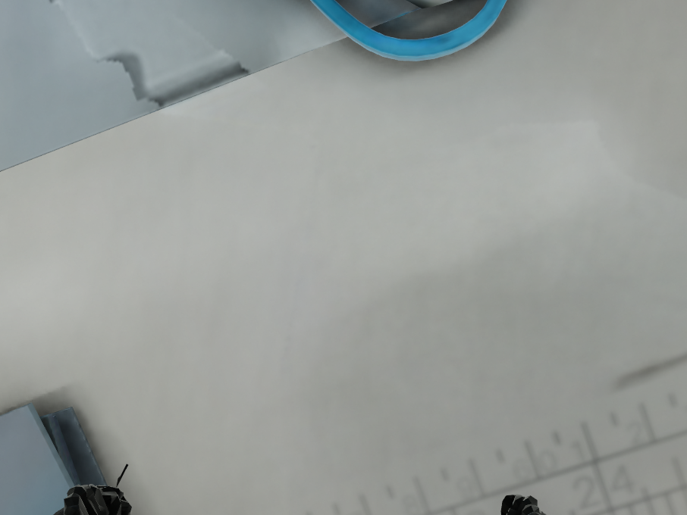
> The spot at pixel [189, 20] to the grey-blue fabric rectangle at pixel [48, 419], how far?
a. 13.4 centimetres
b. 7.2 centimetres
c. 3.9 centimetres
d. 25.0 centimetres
b
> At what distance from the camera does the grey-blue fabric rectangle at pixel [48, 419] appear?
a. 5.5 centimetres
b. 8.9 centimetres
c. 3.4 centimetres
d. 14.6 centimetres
d
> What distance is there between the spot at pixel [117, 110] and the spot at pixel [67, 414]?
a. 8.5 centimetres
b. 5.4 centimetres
b
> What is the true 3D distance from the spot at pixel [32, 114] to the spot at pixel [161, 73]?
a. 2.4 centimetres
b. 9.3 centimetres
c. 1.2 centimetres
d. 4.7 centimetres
a
